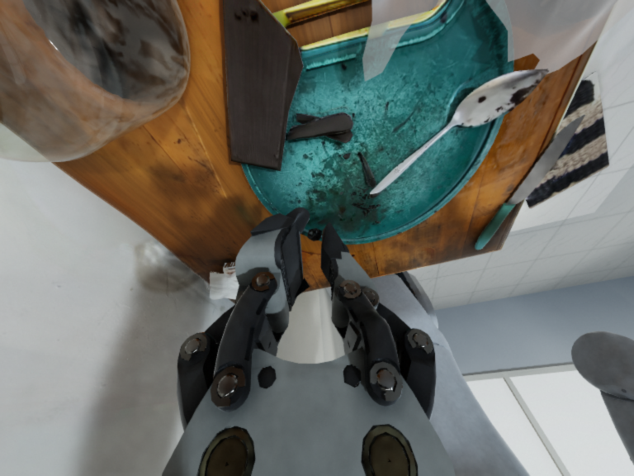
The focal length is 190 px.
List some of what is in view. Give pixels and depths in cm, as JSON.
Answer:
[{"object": "knife", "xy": [521, 193], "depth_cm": 29.6}, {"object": "metal spoon", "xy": [478, 102], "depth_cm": 20.2}, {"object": "dark brown block", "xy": [257, 46], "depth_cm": 16.1}]

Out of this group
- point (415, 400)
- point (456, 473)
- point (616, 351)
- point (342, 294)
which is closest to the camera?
point (415, 400)

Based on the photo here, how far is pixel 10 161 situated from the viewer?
9.37 inches

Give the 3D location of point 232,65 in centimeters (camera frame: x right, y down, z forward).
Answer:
(-7.3, -14.9, 16.8)

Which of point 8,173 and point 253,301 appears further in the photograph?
point 8,173

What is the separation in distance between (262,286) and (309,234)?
0.06 meters

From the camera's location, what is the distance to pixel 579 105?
2.969 ft

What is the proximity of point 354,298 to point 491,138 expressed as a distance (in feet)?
0.93

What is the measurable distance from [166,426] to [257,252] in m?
0.45

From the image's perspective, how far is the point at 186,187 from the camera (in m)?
0.28

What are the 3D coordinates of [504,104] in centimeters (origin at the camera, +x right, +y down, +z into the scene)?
(18.8, -13.3, 19.4)

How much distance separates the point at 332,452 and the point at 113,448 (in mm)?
410

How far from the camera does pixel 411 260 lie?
403 mm

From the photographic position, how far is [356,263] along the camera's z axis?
0.10 metres

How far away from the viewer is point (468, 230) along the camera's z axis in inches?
13.83

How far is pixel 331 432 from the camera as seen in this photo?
0.05 metres

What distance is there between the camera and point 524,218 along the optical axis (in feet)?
4.54

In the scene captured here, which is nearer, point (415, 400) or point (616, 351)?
point (415, 400)
